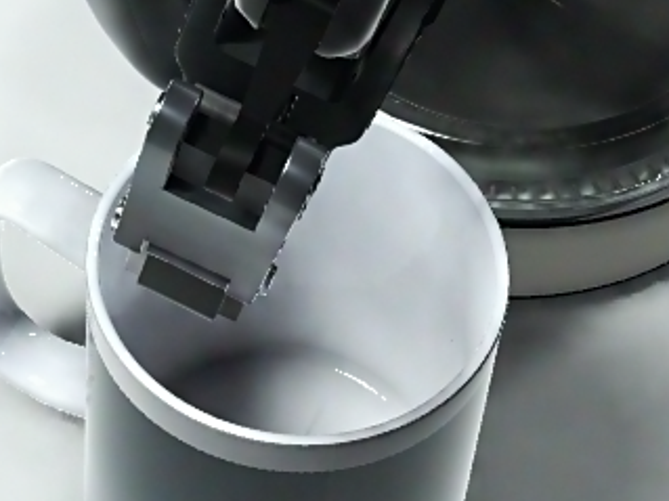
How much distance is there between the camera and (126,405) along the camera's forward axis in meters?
0.602

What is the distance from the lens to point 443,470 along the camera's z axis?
2.033 feet

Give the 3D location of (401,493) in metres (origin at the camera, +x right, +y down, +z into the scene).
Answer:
(0.014, 0.050, 0.612)

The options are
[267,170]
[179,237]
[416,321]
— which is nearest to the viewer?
[267,170]

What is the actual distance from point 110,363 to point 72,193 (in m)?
0.051

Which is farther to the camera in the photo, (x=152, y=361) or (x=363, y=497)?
(x=152, y=361)

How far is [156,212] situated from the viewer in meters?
0.446

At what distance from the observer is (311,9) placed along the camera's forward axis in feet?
1.400

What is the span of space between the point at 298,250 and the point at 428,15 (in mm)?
229

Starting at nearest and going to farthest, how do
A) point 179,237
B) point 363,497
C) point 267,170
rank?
point 267,170 < point 179,237 < point 363,497

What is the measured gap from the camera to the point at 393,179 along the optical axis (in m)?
0.641

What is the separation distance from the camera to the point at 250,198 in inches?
16.93

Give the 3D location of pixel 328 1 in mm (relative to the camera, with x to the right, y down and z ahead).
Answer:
(-1, -36, 427)

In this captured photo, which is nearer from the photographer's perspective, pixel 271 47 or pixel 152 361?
pixel 271 47

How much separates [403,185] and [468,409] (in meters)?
0.058

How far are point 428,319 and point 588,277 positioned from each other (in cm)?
6.8

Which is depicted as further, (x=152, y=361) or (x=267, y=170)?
(x=152, y=361)

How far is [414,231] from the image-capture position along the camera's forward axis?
650 mm

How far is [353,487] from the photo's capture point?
60.0 centimetres

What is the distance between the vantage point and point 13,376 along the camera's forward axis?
683mm

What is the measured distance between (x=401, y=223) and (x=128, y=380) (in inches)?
3.44

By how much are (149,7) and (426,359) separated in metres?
0.108

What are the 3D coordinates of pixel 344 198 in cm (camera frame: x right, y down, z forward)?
(0.2, -1.2, 65.4)
